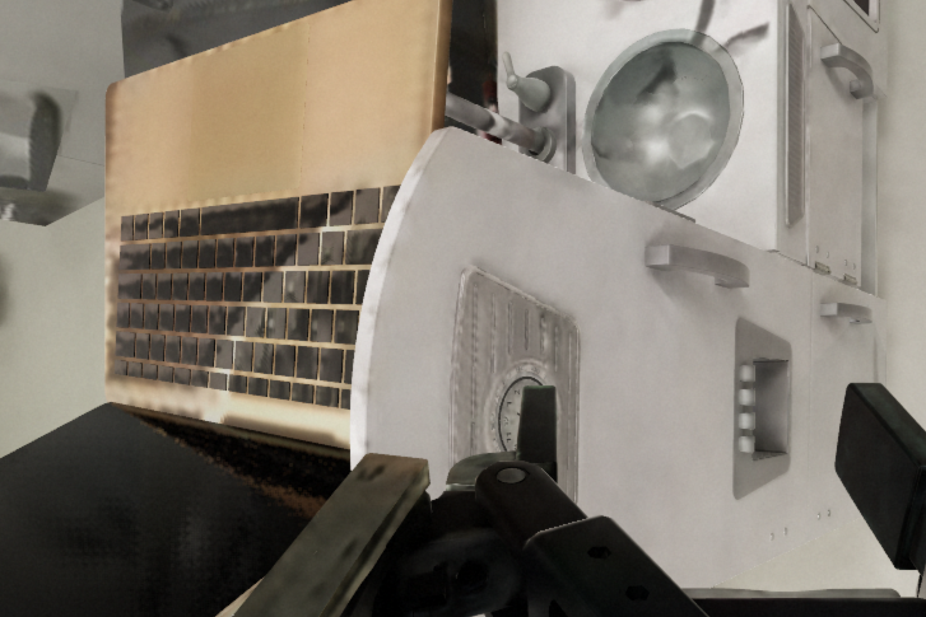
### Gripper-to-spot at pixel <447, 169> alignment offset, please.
Left: 80 millimetres, up: 30 millimetres.

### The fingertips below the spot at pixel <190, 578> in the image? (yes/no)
No.

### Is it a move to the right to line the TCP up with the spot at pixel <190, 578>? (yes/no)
No.

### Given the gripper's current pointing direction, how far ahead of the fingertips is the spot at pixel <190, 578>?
~89 millimetres.

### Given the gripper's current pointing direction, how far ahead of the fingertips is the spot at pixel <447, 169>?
~182 millimetres.

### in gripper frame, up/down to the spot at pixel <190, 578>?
Down: 113 millimetres.

